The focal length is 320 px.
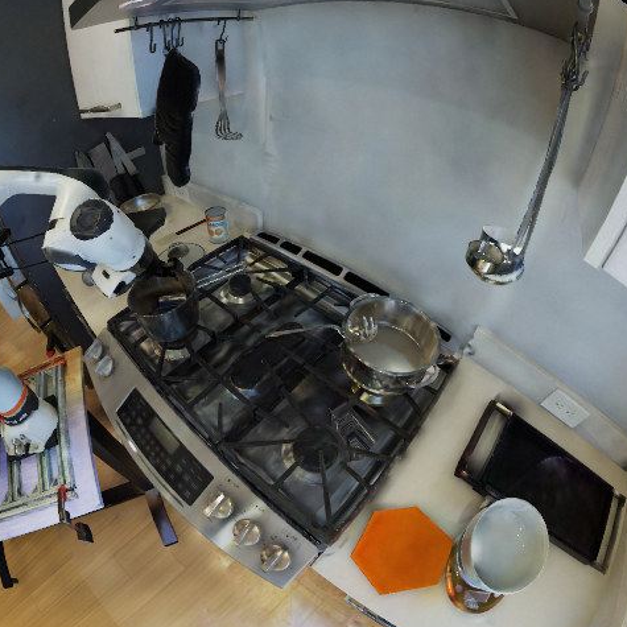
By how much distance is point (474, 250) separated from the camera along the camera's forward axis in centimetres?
39.8

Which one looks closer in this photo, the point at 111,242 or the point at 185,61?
the point at 111,242

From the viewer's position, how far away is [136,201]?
1.231 m

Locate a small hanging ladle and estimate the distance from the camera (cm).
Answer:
(489, 256), 39.4 cm

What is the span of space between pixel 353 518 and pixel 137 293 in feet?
2.263

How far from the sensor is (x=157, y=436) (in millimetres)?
582

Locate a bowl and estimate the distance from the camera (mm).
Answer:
(487, 551), 416 mm

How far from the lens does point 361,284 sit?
2.821 ft

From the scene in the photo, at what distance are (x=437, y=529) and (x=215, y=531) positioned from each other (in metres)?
0.411

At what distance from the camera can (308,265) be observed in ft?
3.036

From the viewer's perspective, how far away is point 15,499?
49.4 centimetres

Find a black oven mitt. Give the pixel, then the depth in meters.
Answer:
(177, 87), 0.497 meters

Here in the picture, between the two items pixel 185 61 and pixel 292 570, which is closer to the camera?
pixel 292 570

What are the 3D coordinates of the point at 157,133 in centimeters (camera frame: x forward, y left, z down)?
(65.7, 38.0, -45.8)

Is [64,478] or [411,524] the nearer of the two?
[411,524]

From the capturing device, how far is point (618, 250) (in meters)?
0.209

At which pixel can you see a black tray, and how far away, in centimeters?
[573,520], 44.3 centimeters

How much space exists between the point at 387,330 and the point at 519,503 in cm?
48.8

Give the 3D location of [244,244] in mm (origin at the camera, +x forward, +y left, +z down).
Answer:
(1026, 223, -227)

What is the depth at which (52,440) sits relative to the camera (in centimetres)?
63.5

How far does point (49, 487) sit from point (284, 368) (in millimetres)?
728
